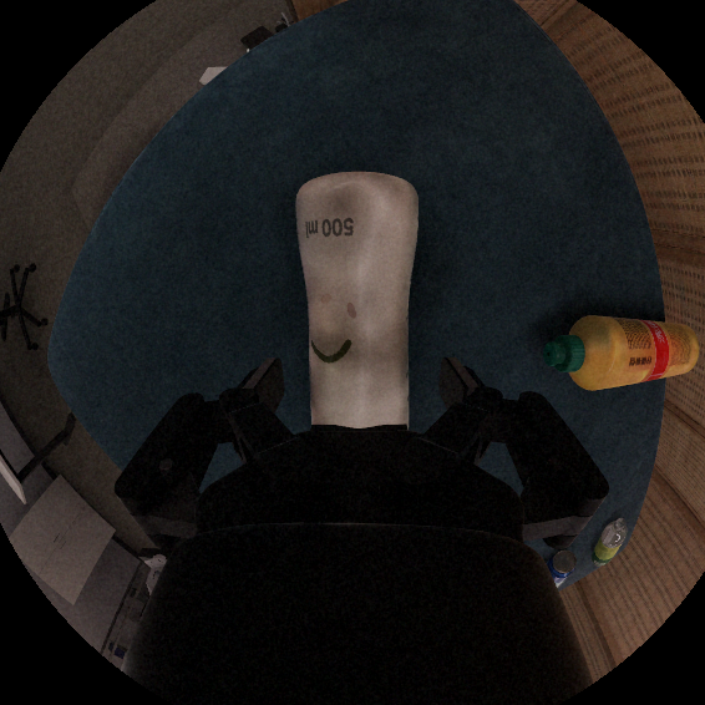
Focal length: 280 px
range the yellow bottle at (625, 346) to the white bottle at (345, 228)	0.210 meters.
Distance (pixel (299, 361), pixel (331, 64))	0.227 meters.
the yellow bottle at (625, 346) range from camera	0.134 meters.
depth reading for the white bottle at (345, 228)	0.111 meters.
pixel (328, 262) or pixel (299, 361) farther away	Pixel (299, 361).
